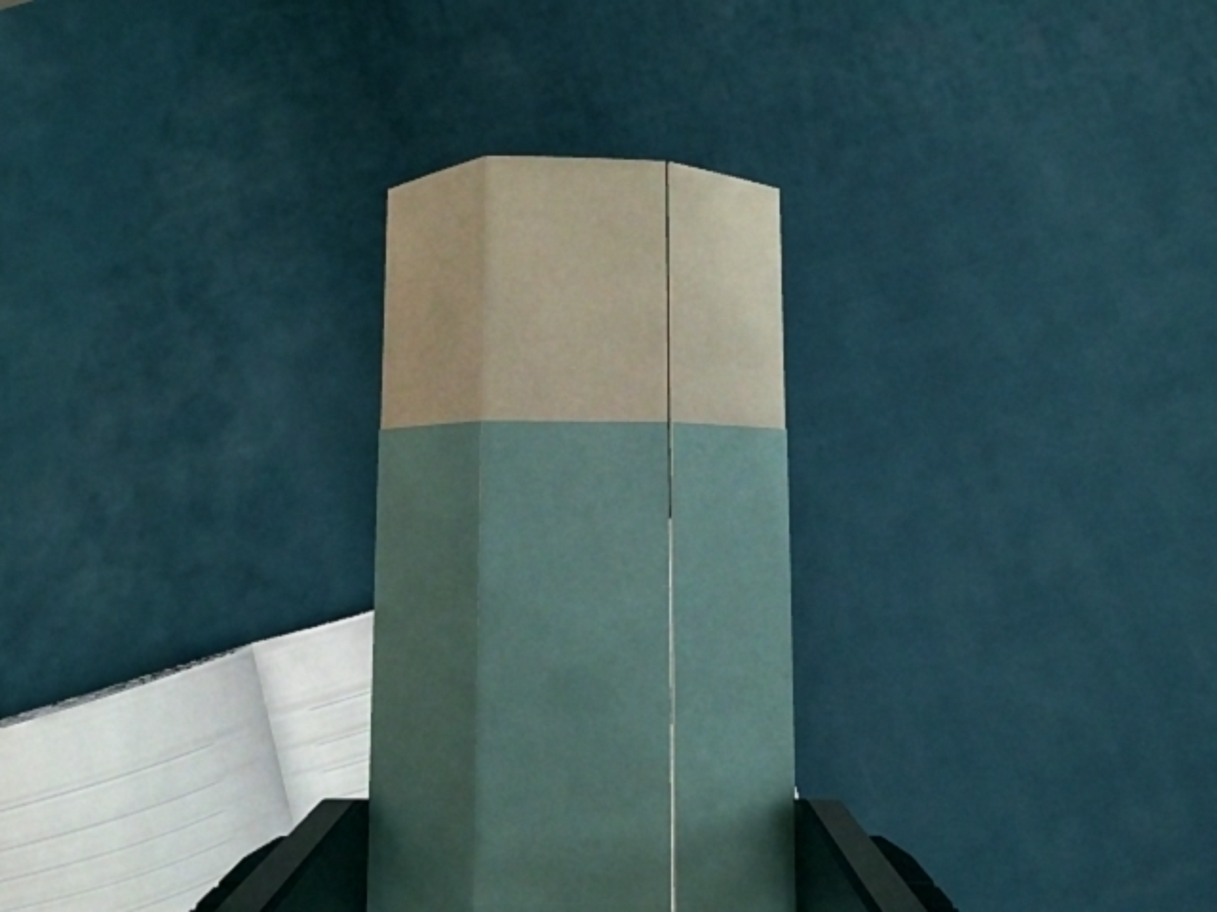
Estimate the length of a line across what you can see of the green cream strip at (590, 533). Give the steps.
Physical size ≈ 6.5 cm
Edge pixels: (376, 533), (789, 533)
Size in pixels = 789 - 376 = 413 px
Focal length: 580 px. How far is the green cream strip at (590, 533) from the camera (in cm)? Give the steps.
Distance = focal length * physical size / size in pixels = 580 * 6.5 / 413 = 9.1 cm
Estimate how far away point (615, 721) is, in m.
0.08
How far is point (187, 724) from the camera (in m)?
0.17
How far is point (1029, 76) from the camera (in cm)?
20.3
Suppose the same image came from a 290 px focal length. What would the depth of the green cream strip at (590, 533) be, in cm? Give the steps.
Distance = focal length * physical size / size in pixels = 290 * 6.5 / 413 = 4.6 cm
